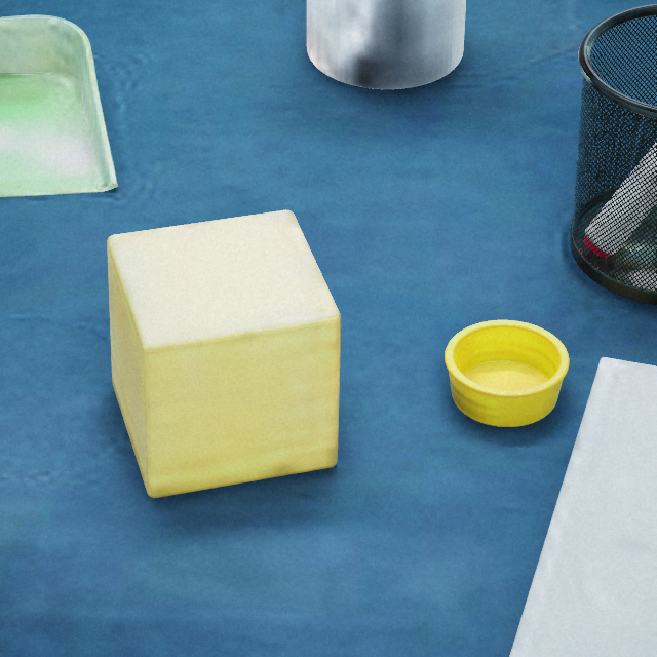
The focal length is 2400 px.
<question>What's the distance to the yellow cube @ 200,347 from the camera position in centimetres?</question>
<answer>84.5 cm</answer>
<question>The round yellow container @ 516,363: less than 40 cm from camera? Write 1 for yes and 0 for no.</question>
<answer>0</answer>
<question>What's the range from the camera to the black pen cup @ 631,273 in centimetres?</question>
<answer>99.2 cm</answer>
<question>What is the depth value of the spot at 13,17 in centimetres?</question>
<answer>110.7 cm</answer>
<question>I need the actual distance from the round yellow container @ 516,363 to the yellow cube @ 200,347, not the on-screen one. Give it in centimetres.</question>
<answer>15.6 cm</answer>
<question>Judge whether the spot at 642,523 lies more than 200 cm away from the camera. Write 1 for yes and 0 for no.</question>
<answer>0</answer>
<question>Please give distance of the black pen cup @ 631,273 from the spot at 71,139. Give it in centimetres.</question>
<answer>26.1 cm</answer>
